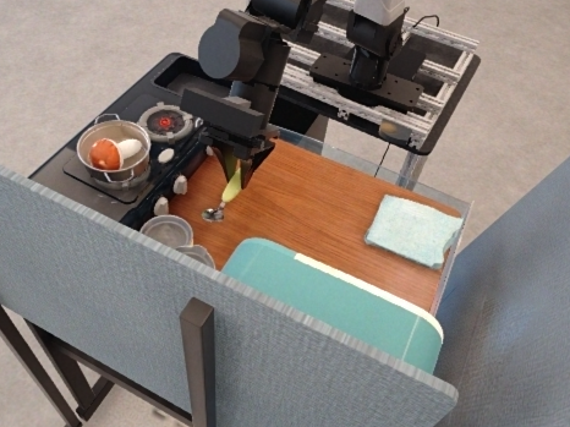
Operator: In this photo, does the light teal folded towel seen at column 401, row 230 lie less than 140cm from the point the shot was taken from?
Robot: yes
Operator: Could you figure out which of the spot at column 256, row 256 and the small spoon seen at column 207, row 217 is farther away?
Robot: the small spoon seen at column 207, row 217
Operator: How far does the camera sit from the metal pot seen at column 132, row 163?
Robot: 70.5cm
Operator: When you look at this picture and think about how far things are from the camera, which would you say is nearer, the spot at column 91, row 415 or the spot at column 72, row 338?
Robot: the spot at column 72, row 338
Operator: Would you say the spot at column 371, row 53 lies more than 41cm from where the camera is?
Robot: yes
